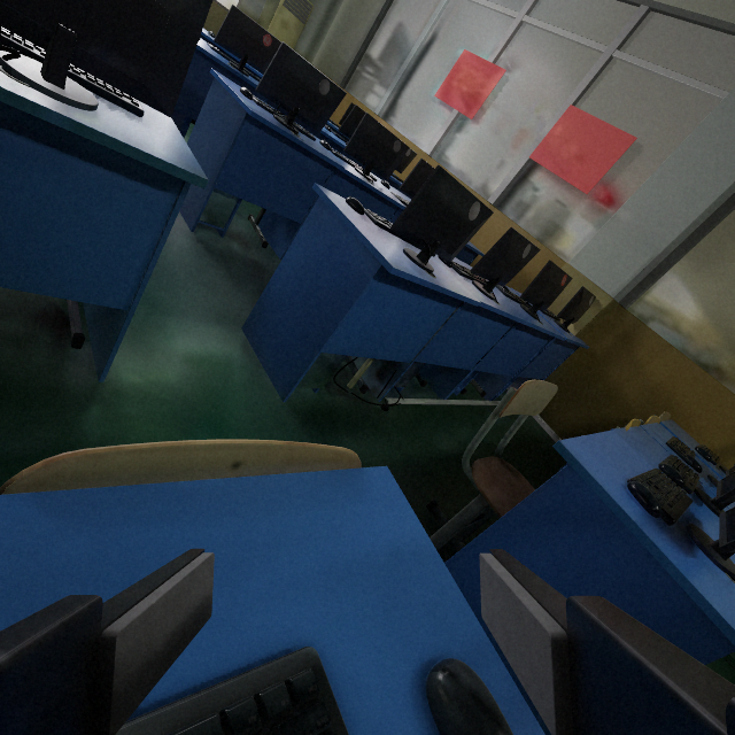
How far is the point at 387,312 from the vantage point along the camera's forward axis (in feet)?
5.83

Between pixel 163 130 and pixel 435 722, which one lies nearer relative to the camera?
pixel 435 722

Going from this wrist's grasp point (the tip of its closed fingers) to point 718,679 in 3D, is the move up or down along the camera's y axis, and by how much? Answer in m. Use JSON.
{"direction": "up", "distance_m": 0.025}

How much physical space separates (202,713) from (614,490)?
1.15 meters

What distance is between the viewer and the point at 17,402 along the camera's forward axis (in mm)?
1144

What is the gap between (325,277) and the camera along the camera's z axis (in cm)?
170.5

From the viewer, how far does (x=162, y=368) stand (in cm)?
155.7

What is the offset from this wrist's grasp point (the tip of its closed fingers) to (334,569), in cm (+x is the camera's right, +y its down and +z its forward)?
(-2.5, 13.1, 28.5)

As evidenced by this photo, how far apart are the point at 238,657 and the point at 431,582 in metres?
0.23

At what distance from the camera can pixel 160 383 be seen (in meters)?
1.50

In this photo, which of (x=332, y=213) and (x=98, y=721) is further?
(x=332, y=213)

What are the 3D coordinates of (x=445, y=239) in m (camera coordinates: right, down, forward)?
(0.326, -0.538, 1.780)

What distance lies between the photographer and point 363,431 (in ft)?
6.68

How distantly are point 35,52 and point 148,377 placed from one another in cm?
91.7

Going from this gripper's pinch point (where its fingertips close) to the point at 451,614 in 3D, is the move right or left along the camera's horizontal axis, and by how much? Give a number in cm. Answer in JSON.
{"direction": "right", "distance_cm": 9.6}

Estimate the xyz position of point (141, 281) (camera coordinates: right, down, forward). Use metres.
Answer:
(-0.627, -0.238, 1.178)

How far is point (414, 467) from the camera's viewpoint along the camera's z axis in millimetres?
2061

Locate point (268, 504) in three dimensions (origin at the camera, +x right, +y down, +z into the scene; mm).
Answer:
(-97, 135, 416)

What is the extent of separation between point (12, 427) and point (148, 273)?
521 millimetres

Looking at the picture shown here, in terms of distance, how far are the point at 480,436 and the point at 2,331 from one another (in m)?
1.53

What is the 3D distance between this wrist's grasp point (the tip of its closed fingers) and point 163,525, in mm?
277

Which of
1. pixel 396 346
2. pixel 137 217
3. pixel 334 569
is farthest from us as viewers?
pixel 396 346

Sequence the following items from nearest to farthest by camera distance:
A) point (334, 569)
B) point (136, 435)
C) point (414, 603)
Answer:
point (334, 569), point (414, 603), point (136, 435)

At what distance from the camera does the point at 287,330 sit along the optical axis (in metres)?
1.84

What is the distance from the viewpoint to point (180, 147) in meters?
1.07

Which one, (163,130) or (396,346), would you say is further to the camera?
(396,346)

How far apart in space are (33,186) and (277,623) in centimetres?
104.8
